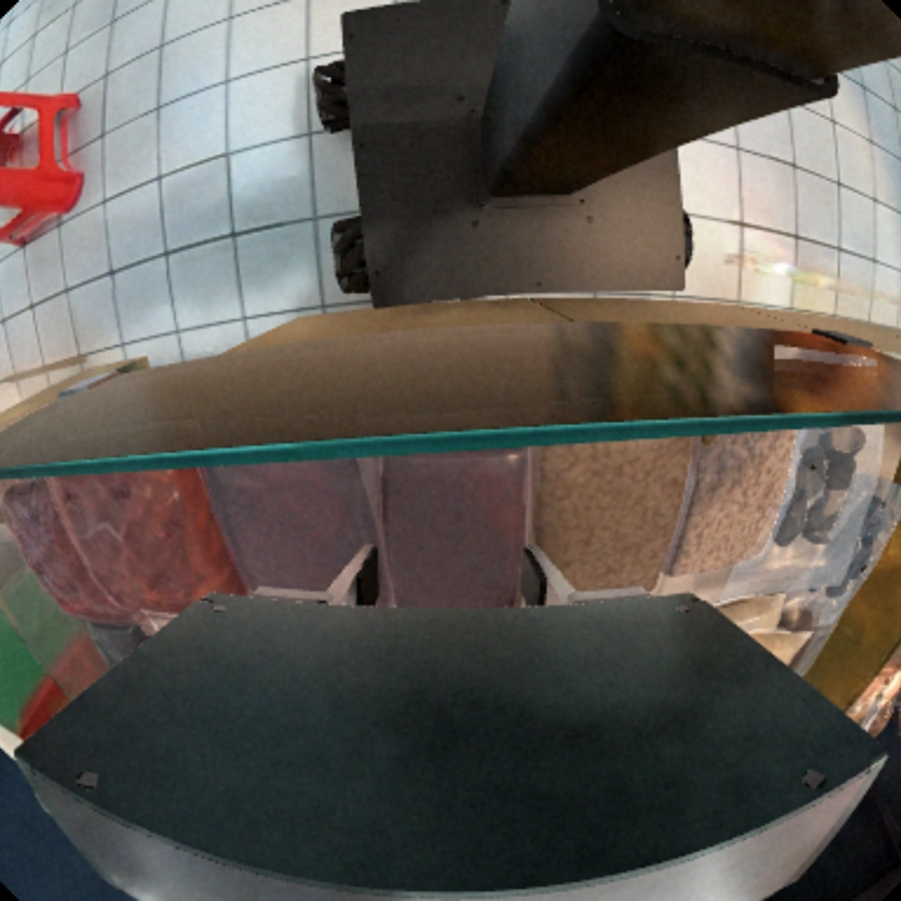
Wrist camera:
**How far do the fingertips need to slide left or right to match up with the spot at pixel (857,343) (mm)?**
right 330

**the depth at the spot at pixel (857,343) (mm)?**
229

